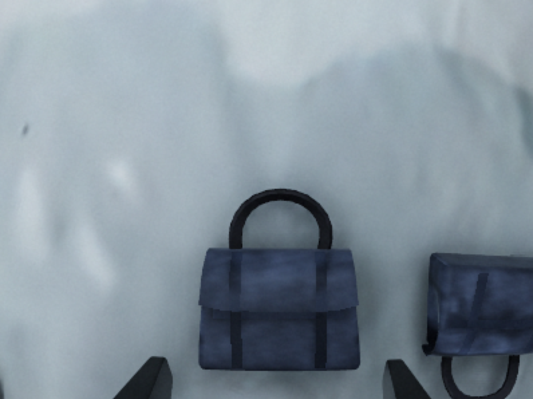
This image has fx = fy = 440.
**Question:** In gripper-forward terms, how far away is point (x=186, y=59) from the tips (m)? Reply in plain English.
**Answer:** Point (x=186, y=59) lies ahead of the gripper tips, along the gripper axis, by 0.054 meters.

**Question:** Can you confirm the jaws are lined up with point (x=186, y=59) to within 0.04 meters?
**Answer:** no

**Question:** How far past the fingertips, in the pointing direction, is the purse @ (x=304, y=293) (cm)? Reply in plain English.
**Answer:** The purse @ (x=304, y=293) lies ahead of the gripper tips, along the gripper axis, by 1.5 centimeters.

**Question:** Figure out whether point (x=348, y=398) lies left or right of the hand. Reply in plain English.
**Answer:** In this image, point (x=348, y=398) sits on the gripper's right.

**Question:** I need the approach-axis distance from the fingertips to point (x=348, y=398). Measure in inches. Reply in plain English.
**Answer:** The axial distance from the jaws to point (x=348, y=398) is 0.5 inches.

